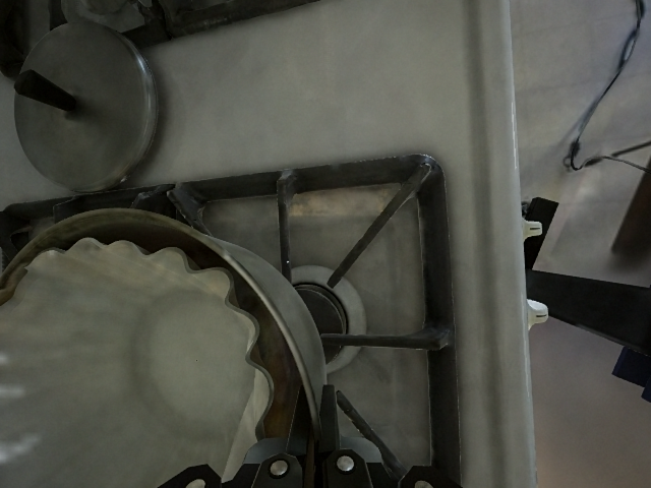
The burner grate at <417, 170> is located 14.7 cm from the end effector's fingertips.
The lateral move that lines the hand up with the silver lid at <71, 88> is 22.6 cm to the left.
To point straight at the silver lid, the robot's hand shifts in its camera picture up.
Only counting the approach direction, the silver lid is forward of the fingertip plane by 12.0 cm.
